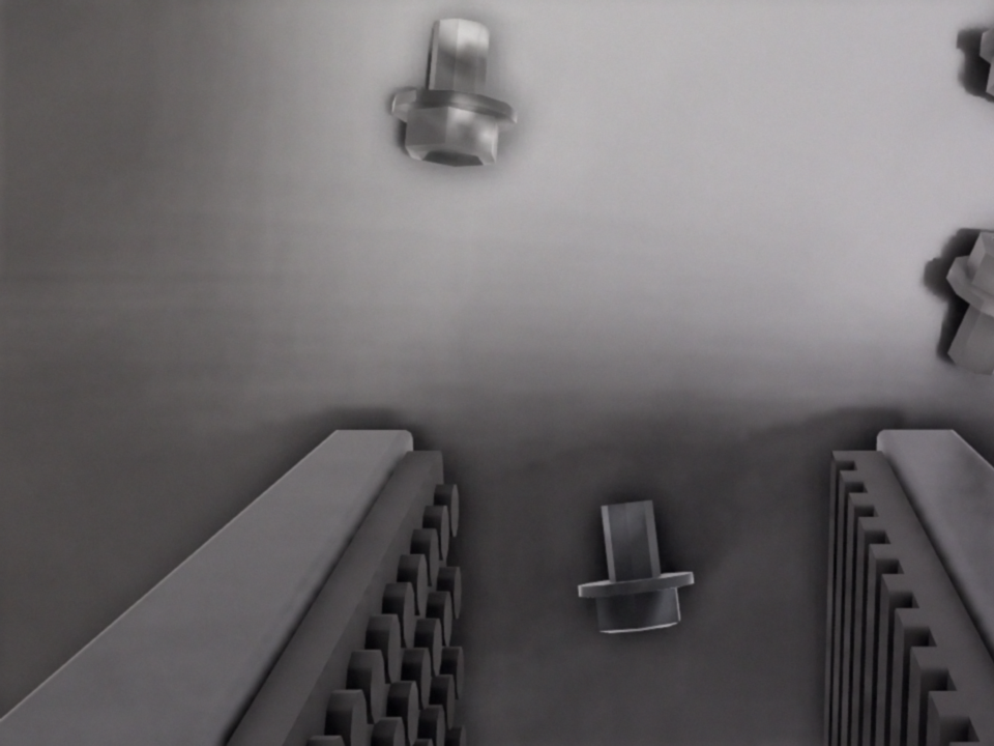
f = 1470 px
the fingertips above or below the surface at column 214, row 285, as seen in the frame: below
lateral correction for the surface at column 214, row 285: left
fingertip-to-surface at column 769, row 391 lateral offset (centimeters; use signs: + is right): 0.8
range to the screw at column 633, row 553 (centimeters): 9.5
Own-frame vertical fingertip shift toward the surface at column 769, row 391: up
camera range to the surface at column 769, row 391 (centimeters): 9.7
